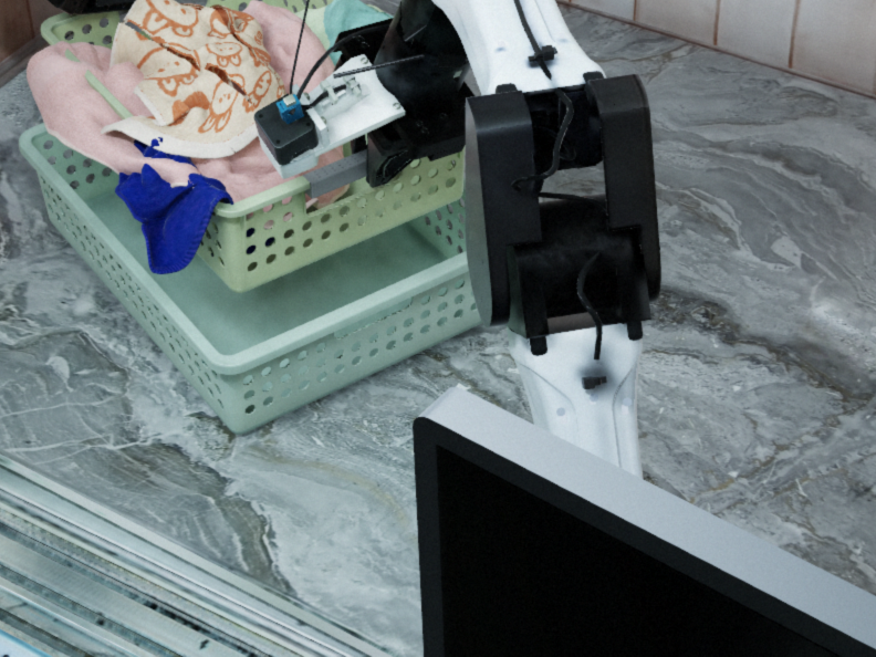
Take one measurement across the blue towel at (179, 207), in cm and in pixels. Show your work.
True size ≈ 6.4 cm
Endpoints: (141, 225), (225, 187)
Apparent size = √((225 - 141)² + (225 - 187)²) = 92 px
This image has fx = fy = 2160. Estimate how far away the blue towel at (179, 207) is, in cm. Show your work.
Depth = focal length · true size / apparent size = 2160 · 6.4 / 92 = 150.3 cm
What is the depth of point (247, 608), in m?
1.439
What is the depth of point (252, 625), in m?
1.425
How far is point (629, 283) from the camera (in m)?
1.116
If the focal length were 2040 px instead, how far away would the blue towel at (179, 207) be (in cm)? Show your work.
Depth = focal length · true size / apparent size = 2040 · 6.4 / 92 = 141.9 cm
